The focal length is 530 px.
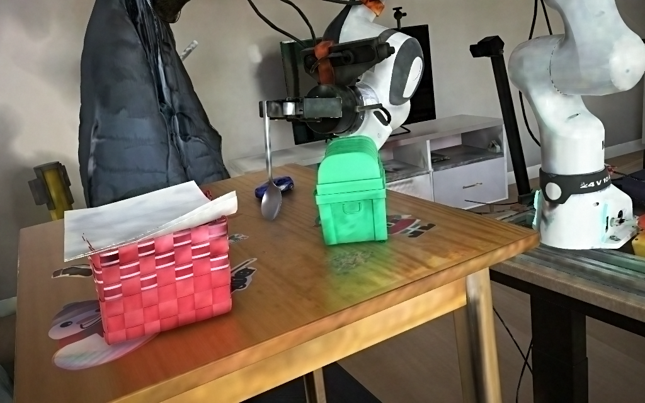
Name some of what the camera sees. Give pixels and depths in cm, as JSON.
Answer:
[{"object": "white paper", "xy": [148, 209], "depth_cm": 51.9}, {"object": "red basket", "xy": [199, 261], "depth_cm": 45.0}, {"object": "green box container", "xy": [339, 186], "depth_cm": 57.9}, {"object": "yellow post", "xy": [58, 192], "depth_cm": 156.8}, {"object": "silver spoon", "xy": [268, 208], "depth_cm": 73.4}]

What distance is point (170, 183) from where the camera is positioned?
1.201m

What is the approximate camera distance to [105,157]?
119.0 centimetres

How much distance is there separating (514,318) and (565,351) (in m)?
1.156

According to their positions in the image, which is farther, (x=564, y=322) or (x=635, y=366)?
(x=635, y=366)

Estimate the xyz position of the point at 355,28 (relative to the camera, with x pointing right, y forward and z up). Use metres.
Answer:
(0.055, 0.887, 0.290)

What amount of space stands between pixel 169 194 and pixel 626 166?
1.555 metres

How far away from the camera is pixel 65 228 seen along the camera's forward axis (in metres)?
0.475

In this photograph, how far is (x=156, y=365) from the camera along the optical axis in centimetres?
40.8

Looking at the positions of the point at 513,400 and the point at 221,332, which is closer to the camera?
the point at 221,332

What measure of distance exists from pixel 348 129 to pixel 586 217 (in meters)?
0.492

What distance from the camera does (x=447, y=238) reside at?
57.9cm

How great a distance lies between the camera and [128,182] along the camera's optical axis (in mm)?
1186

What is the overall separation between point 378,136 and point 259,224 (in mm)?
240

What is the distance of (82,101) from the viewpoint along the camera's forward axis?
128.1cm

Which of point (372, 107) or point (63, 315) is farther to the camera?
point (372, 107)

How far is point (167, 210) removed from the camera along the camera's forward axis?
20.27 inches

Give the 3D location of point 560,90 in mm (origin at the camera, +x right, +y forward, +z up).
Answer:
(428, 956, 200)
